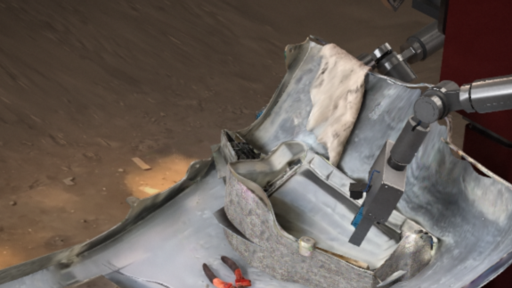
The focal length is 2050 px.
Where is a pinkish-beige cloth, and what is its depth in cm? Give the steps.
Location: (330, 103)
Endpoints: (320, 143), (347, 52)
Apparent size = sqrt((347 - 320)^2 + (143 - 52)^2) = 95 px
Real size: about 18.8 cm
Distance = focal length * real size / apparent size = 2050 * 18.8 / 95 = 405.7 cm
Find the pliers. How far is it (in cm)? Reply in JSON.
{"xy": [227, 286], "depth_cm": 393.9}
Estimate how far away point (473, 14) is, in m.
3.98
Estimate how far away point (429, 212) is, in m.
3.91
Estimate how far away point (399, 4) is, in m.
4.25
